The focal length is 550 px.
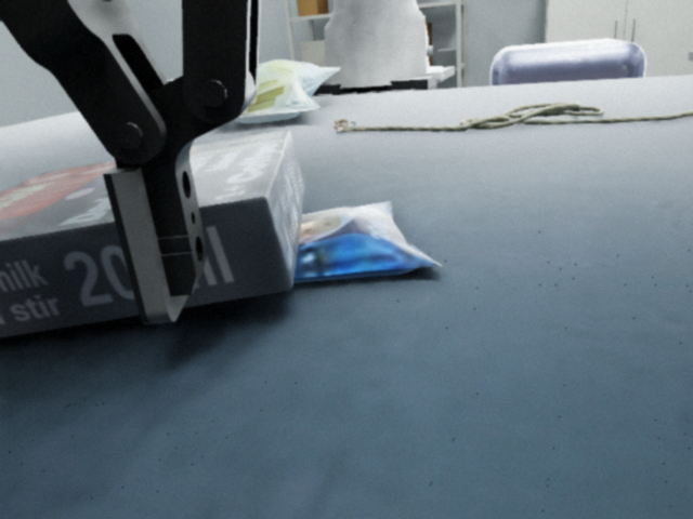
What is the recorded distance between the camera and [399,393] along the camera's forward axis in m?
0.120

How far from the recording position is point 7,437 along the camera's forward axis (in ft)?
0.384

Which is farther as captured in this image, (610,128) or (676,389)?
(610,128)

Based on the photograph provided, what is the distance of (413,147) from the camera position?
36.5 cm

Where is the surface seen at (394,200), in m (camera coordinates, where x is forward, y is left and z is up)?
(0.255, -0.022, 0.027)

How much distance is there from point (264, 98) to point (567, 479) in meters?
0.480

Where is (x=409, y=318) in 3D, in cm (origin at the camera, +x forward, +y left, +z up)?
(15.0, -1.7, -1.6)

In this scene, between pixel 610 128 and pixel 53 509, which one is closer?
pixel 53 509

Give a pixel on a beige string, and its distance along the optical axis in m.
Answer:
(463, 127), 0.399 m

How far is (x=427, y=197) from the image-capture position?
25.5cm

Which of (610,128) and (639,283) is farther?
(610,128)

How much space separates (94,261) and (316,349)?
0.207ft

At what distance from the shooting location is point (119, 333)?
156mm

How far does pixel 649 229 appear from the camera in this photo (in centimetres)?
19.4

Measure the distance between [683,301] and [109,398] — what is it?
0.481ft

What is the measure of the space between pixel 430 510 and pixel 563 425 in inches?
1.32

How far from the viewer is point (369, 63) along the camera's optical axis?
73.6 cm

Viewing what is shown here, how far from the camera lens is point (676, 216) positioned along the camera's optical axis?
204mm

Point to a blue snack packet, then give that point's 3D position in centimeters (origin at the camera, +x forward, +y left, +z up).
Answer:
(371,235), at (18.9, -0.9, 0.8)
